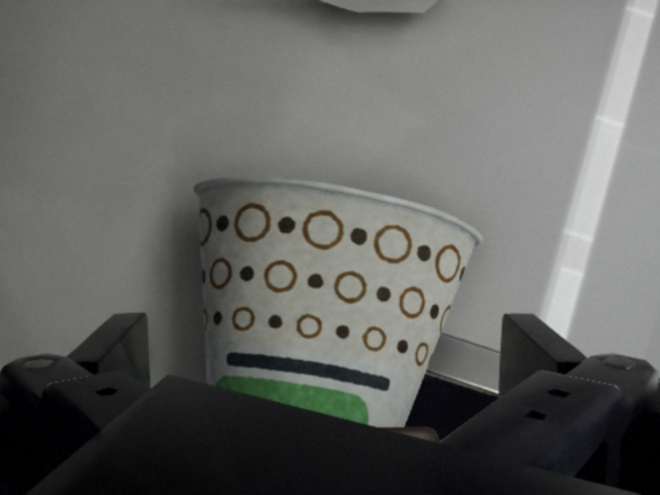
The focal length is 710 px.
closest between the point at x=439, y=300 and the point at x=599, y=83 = point at x=439, y=300
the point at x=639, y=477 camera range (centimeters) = 11
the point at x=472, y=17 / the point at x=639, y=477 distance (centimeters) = 25
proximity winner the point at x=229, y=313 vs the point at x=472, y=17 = point at x=229, y=313
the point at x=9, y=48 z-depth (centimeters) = 30
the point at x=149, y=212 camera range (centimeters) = 30
